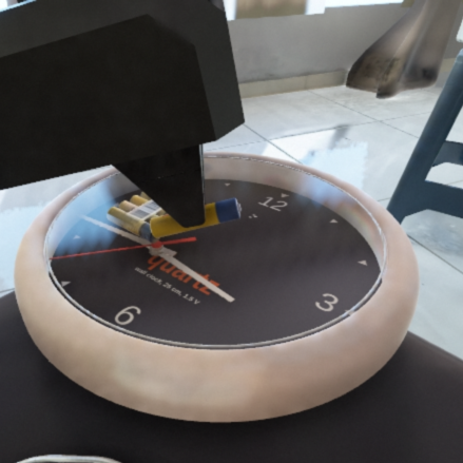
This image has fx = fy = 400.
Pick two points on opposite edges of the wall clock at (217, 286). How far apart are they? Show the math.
True size: about 20.8 cm
Opposite edges: (14, 286), (419, 286)
Apparent size = 419 - 14 = 405 px
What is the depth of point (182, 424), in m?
0.188
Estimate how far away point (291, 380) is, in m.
0.163
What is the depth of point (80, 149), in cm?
7.3
